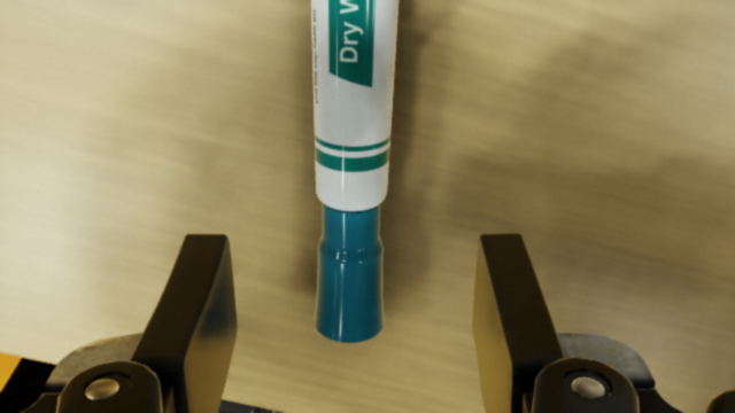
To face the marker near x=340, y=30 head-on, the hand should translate 0.3 cm left and 3.7 cm up.
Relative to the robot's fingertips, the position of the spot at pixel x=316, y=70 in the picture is higher.
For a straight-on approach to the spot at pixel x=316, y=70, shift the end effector 0.8 cm left and 2.8 cm up.
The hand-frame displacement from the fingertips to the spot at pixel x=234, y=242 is 3.2 cm left, 2.2 cm down and 5.2 cm forward.
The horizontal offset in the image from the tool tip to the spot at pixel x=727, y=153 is 9.0 cm right.
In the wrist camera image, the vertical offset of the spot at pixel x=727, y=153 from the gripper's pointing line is 0.3 cm up.
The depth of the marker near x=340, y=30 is 15.1 cm.
